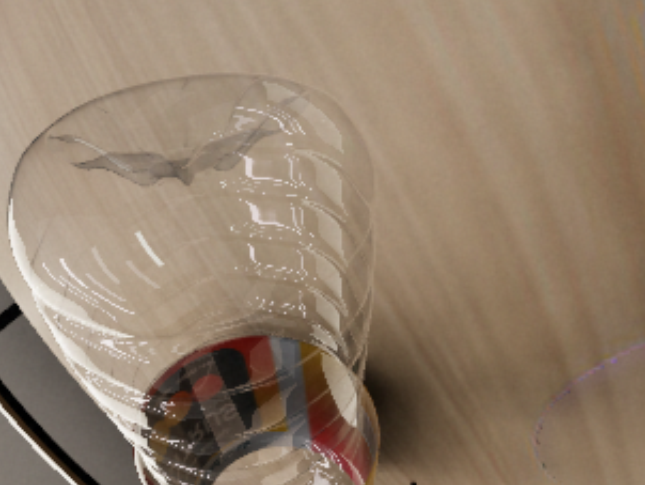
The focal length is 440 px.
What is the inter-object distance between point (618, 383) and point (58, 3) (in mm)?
197

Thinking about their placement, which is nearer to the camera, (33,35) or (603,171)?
(603,171)

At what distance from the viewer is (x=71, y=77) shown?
121 mm

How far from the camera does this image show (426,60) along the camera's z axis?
73 mm

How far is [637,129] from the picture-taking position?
0.202ft

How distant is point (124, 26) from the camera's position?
0.10m

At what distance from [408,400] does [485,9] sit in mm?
112

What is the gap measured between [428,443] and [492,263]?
8.3 cm

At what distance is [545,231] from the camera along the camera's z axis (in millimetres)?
81

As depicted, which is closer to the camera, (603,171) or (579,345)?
(603,171)

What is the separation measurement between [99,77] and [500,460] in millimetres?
180

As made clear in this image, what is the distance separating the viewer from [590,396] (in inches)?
3.90

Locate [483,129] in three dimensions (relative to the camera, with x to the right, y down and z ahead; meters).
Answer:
(0.030, -0.021, 0.076)

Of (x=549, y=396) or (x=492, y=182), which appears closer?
(x=492, y=182)

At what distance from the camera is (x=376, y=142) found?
0.09m

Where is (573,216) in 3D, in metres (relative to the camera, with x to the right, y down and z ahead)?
(0.049, -0.004, 0.076)

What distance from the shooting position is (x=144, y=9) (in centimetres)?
9.4

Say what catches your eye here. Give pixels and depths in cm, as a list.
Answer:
- plastic bottle [212,227]: 4.3 cm
